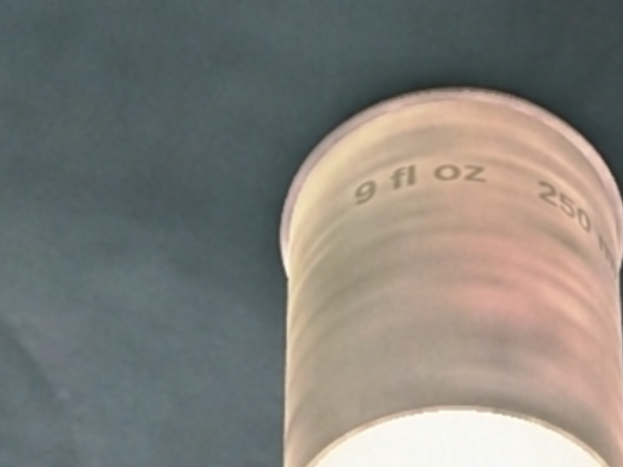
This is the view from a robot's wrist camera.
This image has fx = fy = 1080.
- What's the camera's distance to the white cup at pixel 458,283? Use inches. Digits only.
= 6.7
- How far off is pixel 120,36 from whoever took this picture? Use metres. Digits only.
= 0.214
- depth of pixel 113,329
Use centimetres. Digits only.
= 25.4
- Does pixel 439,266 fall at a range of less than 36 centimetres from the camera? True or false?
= true
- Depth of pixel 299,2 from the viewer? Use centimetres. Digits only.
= 20.6
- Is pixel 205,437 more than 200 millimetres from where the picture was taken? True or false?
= true
